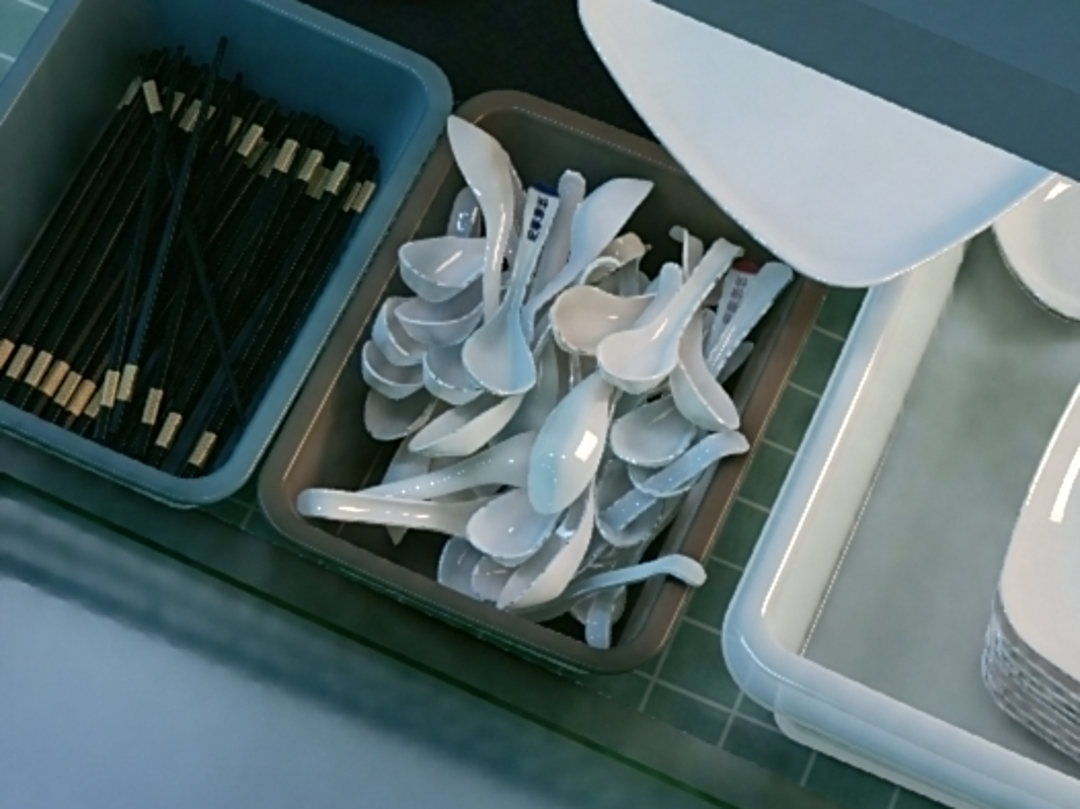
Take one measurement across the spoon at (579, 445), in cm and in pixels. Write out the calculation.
Actual size ≈ 3.5 cm
Opposite edges: (541, 429), (601, 455)
Apparent size = √((601 − 541)² + (455 − 429)²) = 65 px
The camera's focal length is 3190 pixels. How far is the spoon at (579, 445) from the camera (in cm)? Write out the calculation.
Distance = focal length × actual size / apparent size = 3190 × 3.5 / 65 = 171.8 cm
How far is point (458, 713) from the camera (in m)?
1.70
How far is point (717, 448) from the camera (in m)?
1.67
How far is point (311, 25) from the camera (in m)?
1.79
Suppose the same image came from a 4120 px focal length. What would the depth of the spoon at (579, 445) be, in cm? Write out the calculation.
Distance = focal length × actual size / apparent size = 4120 × 3.5 / 65 = 221.8 cm
